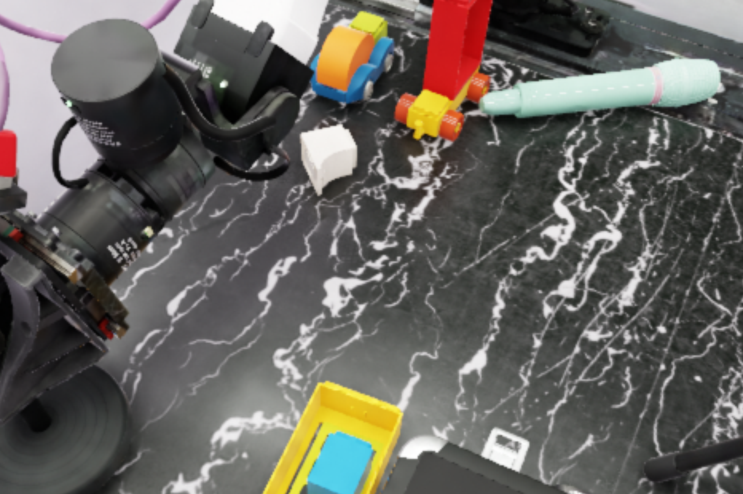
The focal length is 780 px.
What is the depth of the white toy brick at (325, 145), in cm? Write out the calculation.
Actual span: about 4.6 cm
Opposite edges: (318, 129), (339, 176)
Apparent span = sqrt((339 - 318)^2 + (176 - 129)^2) = 51 px
Depth = focal length * actual span / apparent span = 780 * 4.6 / 51 = 70.4 cm
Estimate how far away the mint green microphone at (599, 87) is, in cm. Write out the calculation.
Actual span: about 23.3 cm
Opposite edges: (483, 96), (720, 79)
Apparent span = sqrt((720 - 483)^2 + (96 - 79)^2) = 238 px
Depth = focal length * actual span / apparent span = 780 * 23.3 / 238 = 76.4 cm
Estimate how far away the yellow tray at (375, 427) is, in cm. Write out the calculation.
Actual span: about 6.7 cm
Opposite edges: (287, 444), (379, 483)
Apparent span = sqrt((379 - 287)^2 + (483 - 444)^2) = 100 px
Depth = focal length * actual span / apparent span = 780 * 6.7 / 100 = 52.3 cm
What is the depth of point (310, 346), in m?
0.61
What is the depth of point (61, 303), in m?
0.44
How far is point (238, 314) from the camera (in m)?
0.63
